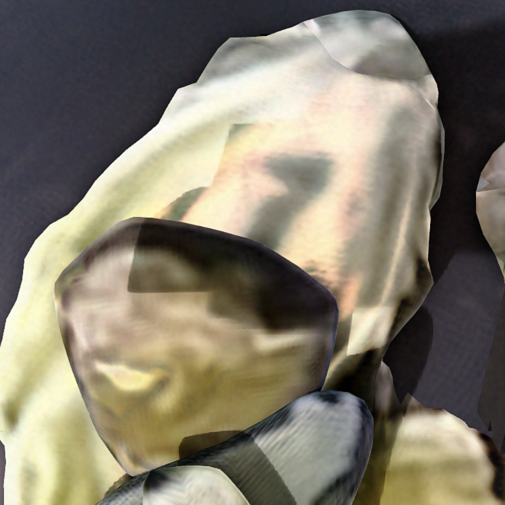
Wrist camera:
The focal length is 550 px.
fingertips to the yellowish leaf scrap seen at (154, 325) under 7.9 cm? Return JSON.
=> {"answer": true}
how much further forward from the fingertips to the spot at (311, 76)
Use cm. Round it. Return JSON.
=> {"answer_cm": 7}
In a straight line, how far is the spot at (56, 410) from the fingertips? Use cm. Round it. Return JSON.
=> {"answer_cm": 7}
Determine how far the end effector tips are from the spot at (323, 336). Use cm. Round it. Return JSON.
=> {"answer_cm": 3}
